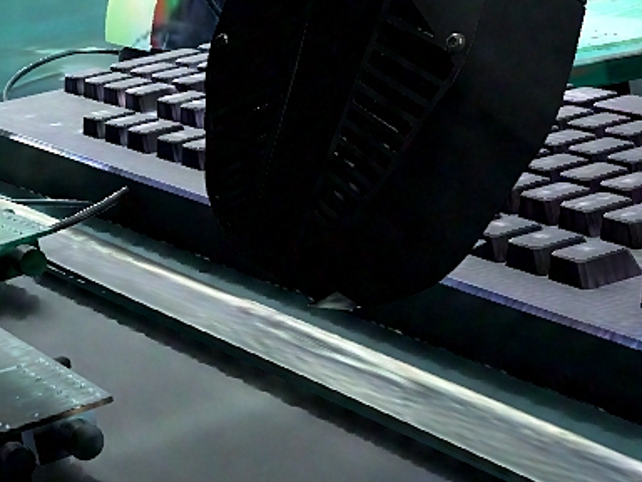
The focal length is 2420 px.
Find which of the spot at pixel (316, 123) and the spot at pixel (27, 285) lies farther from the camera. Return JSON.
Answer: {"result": "spot at pixel (27, 285)"}
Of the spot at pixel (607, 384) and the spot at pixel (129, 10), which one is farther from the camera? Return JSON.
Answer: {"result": "spot at pixel (129, 10)"}
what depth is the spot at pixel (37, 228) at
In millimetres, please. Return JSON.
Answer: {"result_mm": 746}
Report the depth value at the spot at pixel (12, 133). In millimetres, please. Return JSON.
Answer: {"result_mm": 858}
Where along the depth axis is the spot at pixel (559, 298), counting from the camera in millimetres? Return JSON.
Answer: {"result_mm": 570}
